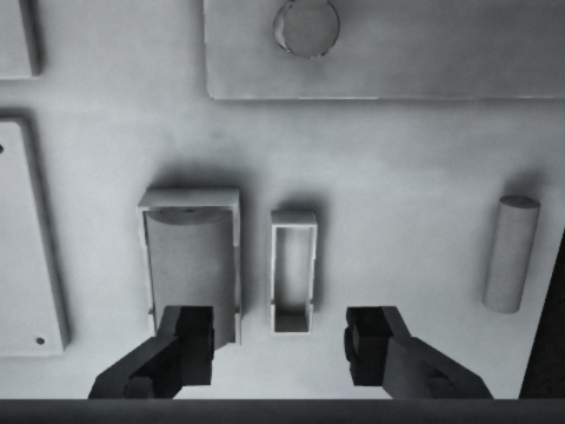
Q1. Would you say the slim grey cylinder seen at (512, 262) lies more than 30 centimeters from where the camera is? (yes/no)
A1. no

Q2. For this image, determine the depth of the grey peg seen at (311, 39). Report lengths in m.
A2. about 0.13 meters

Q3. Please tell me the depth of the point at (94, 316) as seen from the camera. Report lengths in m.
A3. about 0.21 meters

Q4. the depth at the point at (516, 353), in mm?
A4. about 238 millimeters

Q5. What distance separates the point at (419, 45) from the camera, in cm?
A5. about 17 centimeters

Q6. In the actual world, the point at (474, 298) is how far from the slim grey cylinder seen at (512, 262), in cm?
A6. about 3 centimeters

